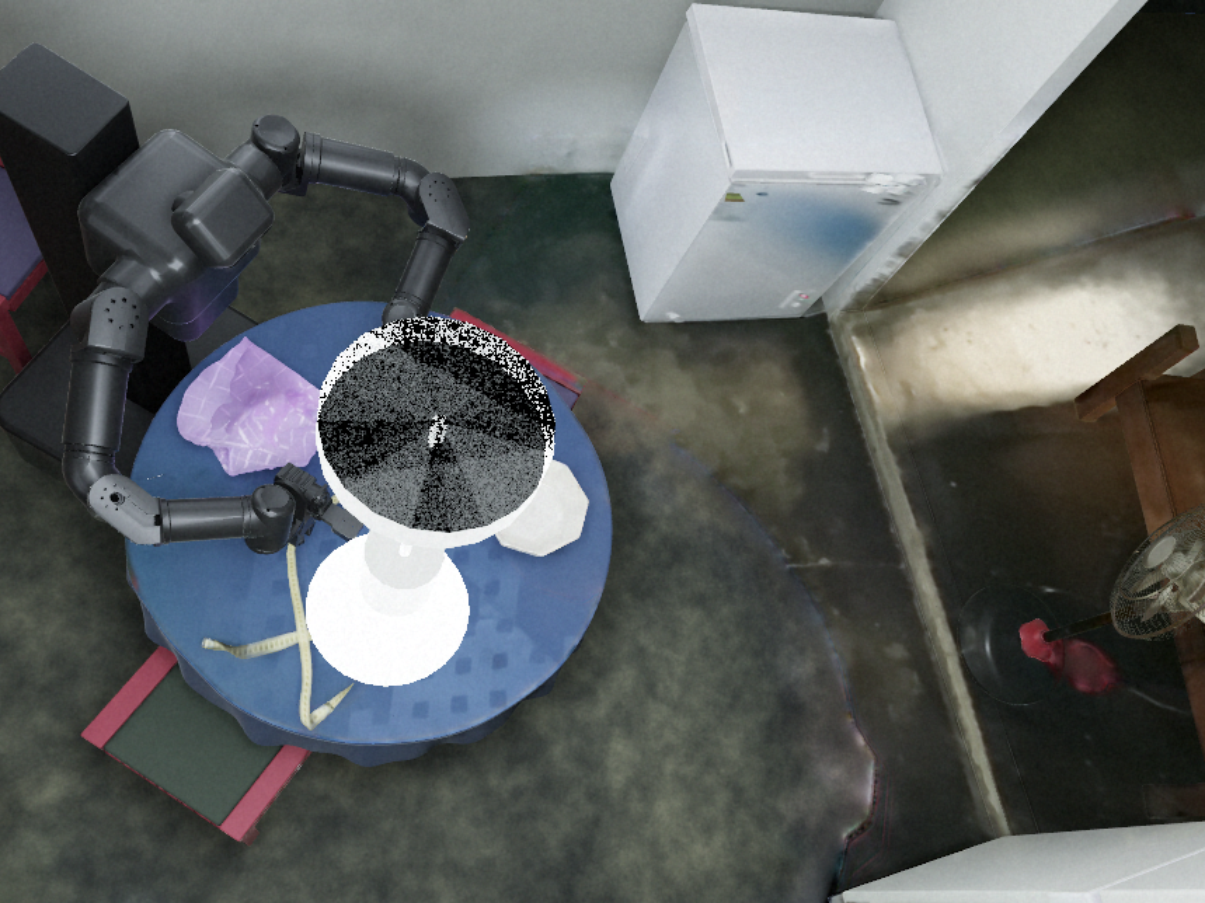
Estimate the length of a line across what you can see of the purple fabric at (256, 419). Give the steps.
Actual size ≈ 28.3 cm
Edge pixels: (198, 375), (309, 459)
Apparent size = √((309 − 198)² + (459 − 375)²) = 139 px
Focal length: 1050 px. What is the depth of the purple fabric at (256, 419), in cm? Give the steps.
Distance from the camera = focal length × actual size / apparent size = 1050 × 28.3 / 139 = 213.8 cm
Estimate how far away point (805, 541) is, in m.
3.44
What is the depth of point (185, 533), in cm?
180.7
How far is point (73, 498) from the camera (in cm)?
278.7
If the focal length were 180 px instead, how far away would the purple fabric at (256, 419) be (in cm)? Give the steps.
Distance from the camera = focal length × actual size / apparent size = 180 × 28.3 / 139 = 36.6 cm
